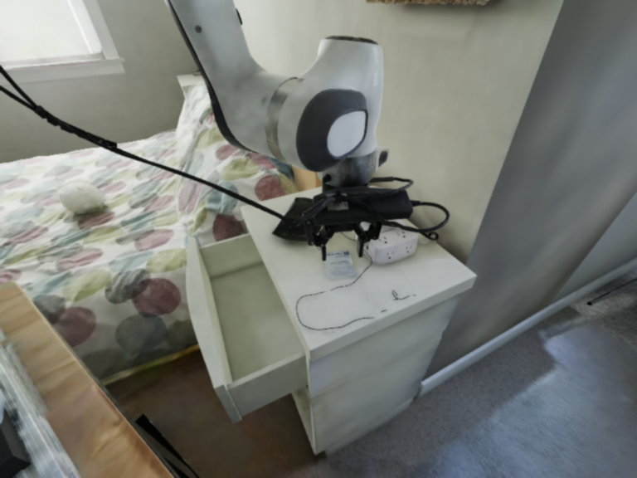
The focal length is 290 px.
So is the small wipe sachet located at (342, 268) further from the camera than 30 centimetres, would you say?
Yep

From where the camera stands, is the surface at (289, 435) or the surface at (331, 290) closer?
The surface at (331, 290)

At what distance from the camera does the surface at (600, 2) appear, in centimeters?
About 37.6 centimetres

So how far away from us is the surface at (631, 407) in this picture, in centimeters?
About 97.7 centimetres

Tell me if the surface at (452, 343) is farther away than the surface at (370, 87).
Yep

